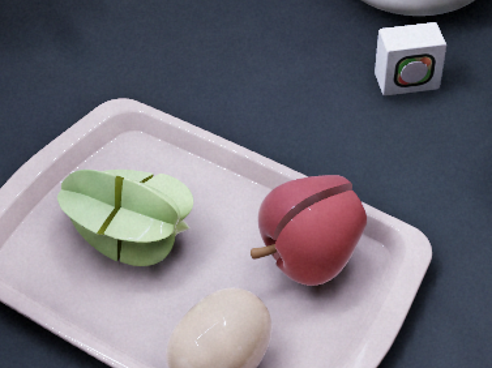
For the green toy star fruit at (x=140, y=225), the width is sixty-five millimetres.
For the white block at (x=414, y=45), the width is forty-two millimetres.
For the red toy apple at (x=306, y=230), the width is fifty-two millimetres.
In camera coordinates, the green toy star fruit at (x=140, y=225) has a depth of five hundred millimetres.
